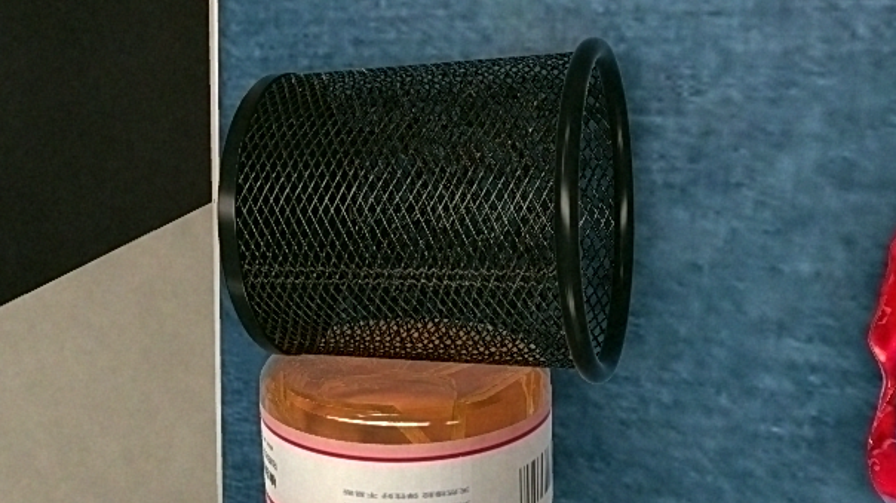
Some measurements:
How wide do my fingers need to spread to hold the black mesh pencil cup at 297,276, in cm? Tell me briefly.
roughly 7.8 centimetres
